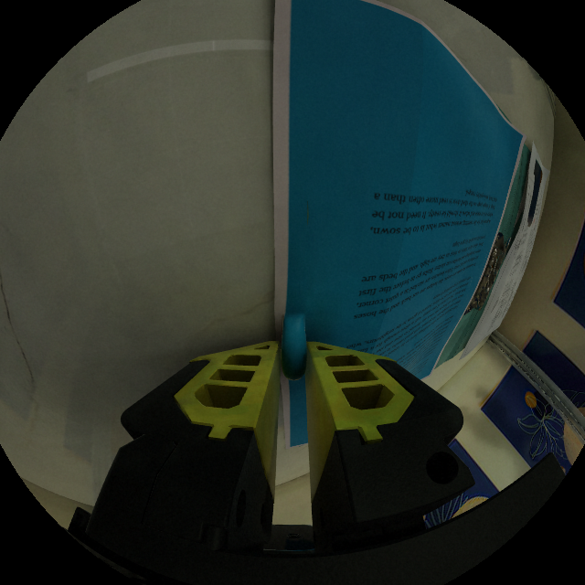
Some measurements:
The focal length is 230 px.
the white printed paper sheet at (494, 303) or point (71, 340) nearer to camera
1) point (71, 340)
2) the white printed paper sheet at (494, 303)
1)
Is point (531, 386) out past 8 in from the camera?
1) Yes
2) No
1)
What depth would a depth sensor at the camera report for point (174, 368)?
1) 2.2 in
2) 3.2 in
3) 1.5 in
2)
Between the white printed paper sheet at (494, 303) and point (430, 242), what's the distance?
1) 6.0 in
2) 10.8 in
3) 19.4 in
2)
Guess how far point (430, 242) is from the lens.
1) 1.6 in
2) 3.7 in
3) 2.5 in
2)
